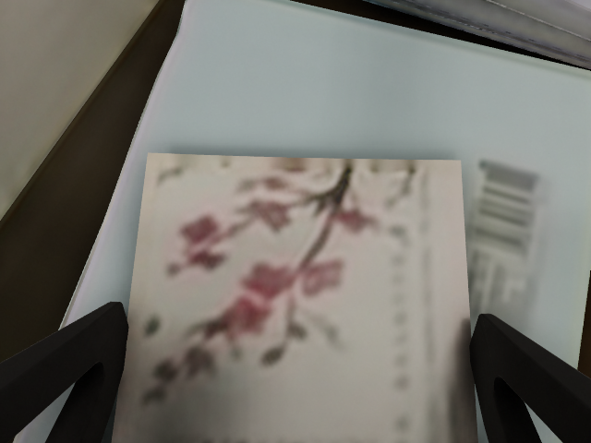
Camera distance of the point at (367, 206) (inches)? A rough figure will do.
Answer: The point at (367, 206) sits about 5 inches away.
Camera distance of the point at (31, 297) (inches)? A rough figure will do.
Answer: The point at (31, 297) sits about 6 inches away.
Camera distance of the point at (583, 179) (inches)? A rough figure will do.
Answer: The point at (583, 179) sits about 5 inches away.
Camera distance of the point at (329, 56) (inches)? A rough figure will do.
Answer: The point at (329, 56) sits about 6 inches away.
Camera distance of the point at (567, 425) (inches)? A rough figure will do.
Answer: The point at (567, 425) sits about 3 inches away.
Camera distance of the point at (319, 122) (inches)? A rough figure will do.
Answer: The point at (319, 122) sits about 5 inches away.
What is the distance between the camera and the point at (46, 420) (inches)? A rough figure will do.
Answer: Its depth is about 5 inches.
